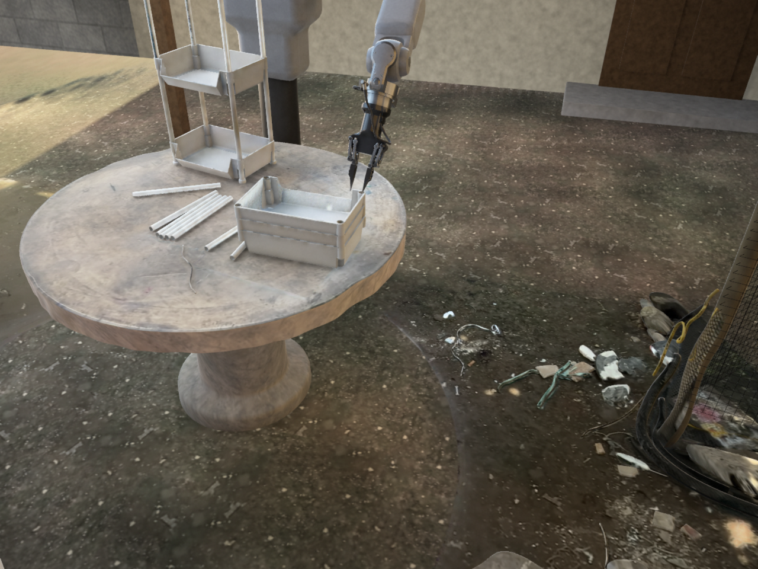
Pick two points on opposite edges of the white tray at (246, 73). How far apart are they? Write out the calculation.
True size ≈ 30.5 cm
Opposite edges: (154, 60), (263, 79)
Size in pixels = √((263 - 154)² + (79 - 60)²) = 111 px
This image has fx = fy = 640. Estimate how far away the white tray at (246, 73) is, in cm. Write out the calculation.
Distance = focal length × true size / size in pixels = 640 × 30.5 / 111 = 175.9 cm
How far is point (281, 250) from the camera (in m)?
1.52
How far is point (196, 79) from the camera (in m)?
1.84
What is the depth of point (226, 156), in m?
2.00
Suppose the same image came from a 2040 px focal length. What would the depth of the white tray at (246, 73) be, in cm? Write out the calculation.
Distance = focal length × true size / size in pixels = 2040 × 30.5 / 111 = 560.5 cm
